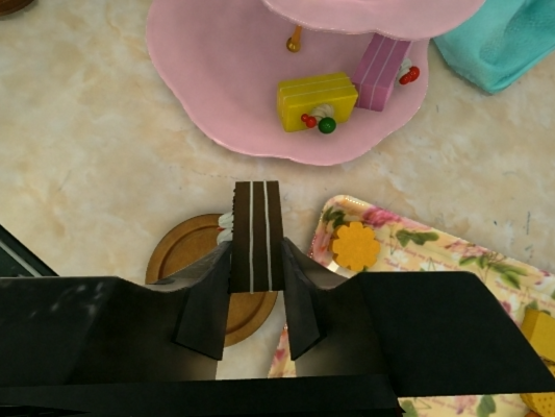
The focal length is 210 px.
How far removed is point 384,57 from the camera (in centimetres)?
18.7

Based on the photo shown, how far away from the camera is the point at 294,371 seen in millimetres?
186

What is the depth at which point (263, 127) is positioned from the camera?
0.192m

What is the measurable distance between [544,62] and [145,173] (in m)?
0.463

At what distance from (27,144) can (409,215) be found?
0.360m

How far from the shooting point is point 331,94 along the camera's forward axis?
0.580 feet

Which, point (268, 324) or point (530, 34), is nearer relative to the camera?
point (268, 324)

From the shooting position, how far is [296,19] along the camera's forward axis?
0.299 feet

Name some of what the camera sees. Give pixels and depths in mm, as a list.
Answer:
- yellow cake block [317, 105]: 177 mm
- flower-shaped toy food [359, 249]: 195 mm
- rectangular yellow biscuit [553, 349]: 210 mm
- dark chocolate cake slice [261, 264]: 122 mm

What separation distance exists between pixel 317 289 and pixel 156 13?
25.3cm

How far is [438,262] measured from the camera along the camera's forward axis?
0.215 meters

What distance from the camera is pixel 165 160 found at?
19.3 cm

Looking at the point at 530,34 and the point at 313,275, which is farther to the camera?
the point at 530,34

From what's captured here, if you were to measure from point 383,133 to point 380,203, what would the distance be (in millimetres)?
66

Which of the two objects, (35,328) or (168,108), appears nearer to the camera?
(35,328)

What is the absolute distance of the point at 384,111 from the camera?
0.204m

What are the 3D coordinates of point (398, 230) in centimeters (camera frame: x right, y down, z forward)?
(11.4, 2.1, 20.7)

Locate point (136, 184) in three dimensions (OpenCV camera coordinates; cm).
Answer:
(-12.7, -2.2, 18.7)
